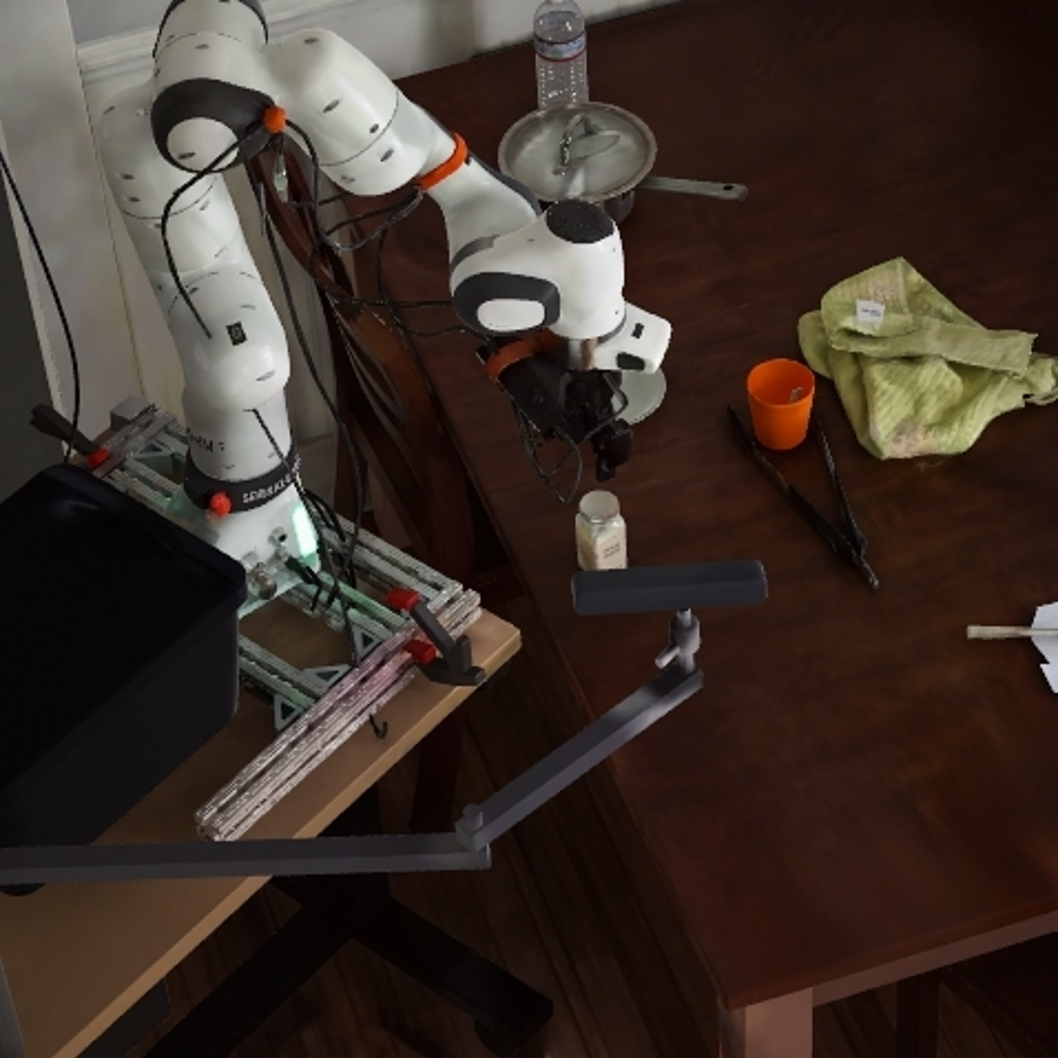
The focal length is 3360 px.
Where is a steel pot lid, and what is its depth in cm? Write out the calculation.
Location: (612, 147)
Edges: (498, 155), (655, 148)
Span in pixels = √((655 − 498)² + (155 − 148)²) = 157 px
Physical span ≈ 19.3 cm
Depth = focal length × physical span / span in pixels = 3360 × 19.3 / 157 = 413.0 cm
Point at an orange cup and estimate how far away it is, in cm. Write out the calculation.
Location: (769, 403)
Edges: (780, 358), (780, 449)
Span in pixels = 449 − 358 = 91 px
Physical span ≈ 10.4 cm
Depth = focal length × physical span / span in pixels = 3360 × 10.4 / 91 = 384.0 cm
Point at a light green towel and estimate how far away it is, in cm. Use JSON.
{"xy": [919, 381], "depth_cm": 383.5}
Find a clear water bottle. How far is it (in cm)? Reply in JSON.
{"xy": [561, 56], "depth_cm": 419.9}
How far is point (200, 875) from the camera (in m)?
3.089
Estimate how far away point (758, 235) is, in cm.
410.6
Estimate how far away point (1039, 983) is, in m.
3.667
